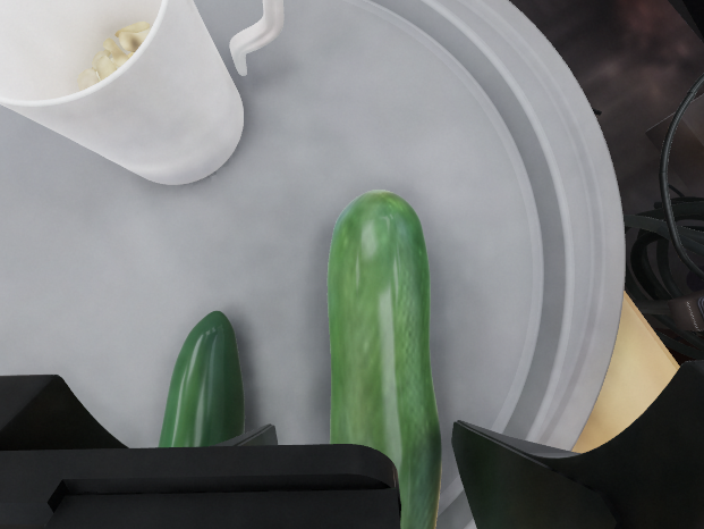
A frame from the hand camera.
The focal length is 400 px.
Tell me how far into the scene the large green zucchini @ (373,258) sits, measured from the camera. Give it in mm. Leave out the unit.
145

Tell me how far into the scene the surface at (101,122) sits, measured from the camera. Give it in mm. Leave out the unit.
125

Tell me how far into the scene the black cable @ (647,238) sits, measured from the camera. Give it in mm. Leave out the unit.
285

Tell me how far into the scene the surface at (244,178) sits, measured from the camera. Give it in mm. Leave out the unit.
193

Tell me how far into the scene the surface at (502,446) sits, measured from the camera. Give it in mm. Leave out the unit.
102

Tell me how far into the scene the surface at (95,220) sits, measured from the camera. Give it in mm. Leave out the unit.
194

